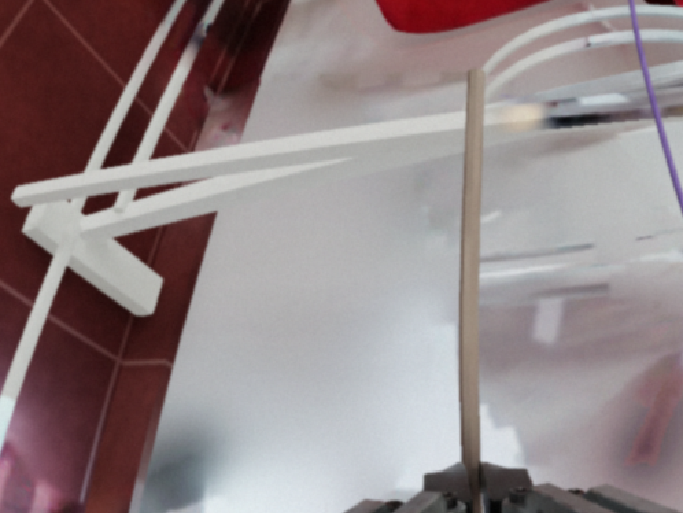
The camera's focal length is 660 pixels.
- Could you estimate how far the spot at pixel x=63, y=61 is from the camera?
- approximately 91.3cm
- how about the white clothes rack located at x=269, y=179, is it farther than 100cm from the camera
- no
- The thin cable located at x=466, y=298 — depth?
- approximately 22.4cm
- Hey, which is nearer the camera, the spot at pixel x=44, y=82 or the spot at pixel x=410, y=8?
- the spot at pixel x=44, y=82
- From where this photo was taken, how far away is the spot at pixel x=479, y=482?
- approximately 21.3cm
